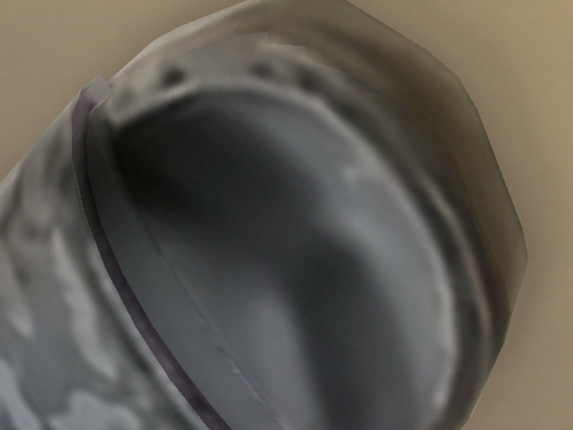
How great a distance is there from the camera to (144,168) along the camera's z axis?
0.186 metres

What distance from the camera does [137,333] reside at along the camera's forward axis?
169 millimetres

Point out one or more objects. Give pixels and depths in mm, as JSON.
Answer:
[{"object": "grey camo slide sandal", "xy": [278, 291], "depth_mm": 192}]

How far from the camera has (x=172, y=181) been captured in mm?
185

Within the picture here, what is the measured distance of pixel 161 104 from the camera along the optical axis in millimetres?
174

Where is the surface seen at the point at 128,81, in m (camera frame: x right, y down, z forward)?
(-0.031, -0.026, 0.175)

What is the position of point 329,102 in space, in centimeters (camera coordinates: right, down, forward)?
(0.8, -2.0, 15.8)

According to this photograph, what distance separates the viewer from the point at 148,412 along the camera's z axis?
179 millimetres

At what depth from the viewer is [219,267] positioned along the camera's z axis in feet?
0.638

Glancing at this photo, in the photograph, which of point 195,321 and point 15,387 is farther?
point 195,321

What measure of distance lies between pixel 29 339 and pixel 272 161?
6.0 centimetres

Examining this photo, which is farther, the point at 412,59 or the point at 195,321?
the point at 195,321

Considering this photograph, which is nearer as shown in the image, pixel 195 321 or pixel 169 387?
pixel 169 387

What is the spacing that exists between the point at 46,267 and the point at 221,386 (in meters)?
0.065

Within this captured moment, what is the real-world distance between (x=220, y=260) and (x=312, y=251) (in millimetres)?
23

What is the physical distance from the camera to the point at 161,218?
0.631ft

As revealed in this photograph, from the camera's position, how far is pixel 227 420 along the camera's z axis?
227mm
